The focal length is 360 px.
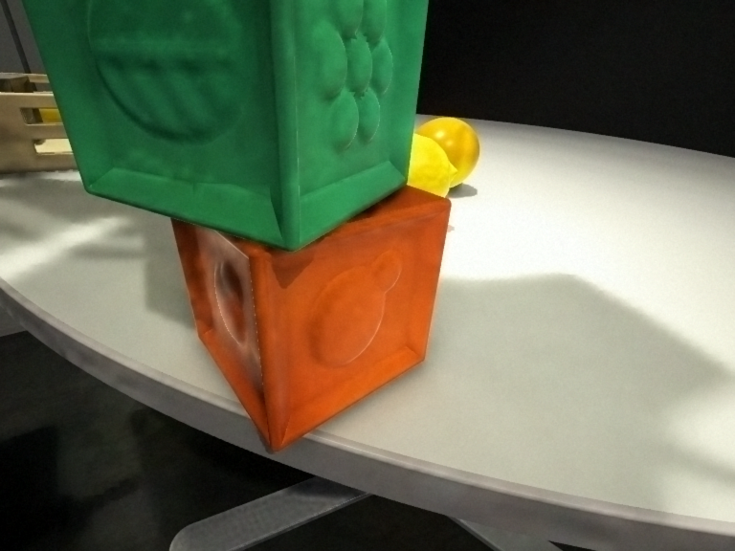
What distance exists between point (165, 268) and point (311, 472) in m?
0.113

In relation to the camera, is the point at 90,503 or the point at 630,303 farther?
the point at 90,503

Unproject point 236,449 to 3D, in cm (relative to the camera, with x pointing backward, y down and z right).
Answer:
(-88.0, 42.6, -32.0)

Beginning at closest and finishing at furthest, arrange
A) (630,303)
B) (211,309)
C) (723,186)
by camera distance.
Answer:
(211,309), (630,303), (723,186)

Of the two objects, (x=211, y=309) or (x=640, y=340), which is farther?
(x=640, y=340)

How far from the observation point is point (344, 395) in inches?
3.80

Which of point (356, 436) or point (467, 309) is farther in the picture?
point (467, 309)

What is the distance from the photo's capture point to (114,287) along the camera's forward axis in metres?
0.143

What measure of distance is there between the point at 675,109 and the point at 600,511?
3.375 ft

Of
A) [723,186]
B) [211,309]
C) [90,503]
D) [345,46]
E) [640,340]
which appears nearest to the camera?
[345,46]

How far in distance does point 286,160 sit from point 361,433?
0.071 metres

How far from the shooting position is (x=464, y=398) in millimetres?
105

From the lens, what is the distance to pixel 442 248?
9.6 centimetres

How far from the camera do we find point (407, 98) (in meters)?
0.087

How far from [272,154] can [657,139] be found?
1.067 meters

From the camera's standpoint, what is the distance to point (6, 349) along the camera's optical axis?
1101 mm

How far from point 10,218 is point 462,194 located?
293mm

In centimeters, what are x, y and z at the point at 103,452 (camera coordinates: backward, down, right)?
(-84.3, 41.7, -61.9)

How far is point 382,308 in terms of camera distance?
9.4 centimetres

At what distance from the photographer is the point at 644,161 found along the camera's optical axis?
0.514 m

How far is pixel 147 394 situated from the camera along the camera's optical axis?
10.9cm

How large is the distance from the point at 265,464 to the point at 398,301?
35.77 inches

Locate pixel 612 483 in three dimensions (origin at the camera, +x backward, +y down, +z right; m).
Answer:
(-0.085, 0.049, 0.058)
